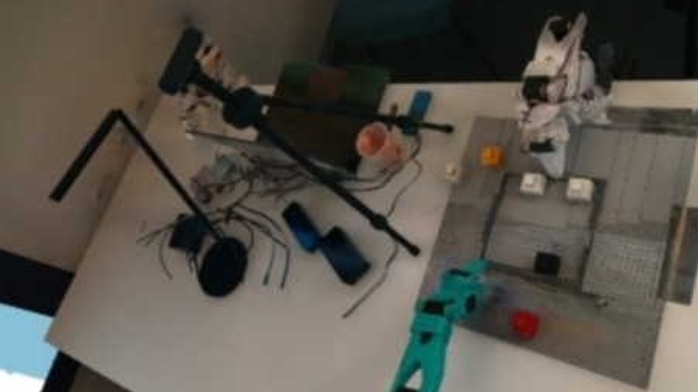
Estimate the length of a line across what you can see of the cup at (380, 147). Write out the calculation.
True size ≈ 9.5 cm
Edges: (363, 130), (396, 163)
Size in the image = √((396 - 363)² + (163 - 130)²) = 47 px
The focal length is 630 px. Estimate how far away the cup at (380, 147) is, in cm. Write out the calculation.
Depth = focal length · true size / size in the image = 630 · 9.5 / 47 = 127.3 cm
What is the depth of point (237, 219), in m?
1.47
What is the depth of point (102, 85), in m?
1.95
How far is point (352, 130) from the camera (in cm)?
139.2
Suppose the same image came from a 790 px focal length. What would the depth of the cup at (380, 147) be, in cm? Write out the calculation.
Depth = focal length · true size / size in the image = 790 · 9.5 / 47 = 159.7 cm
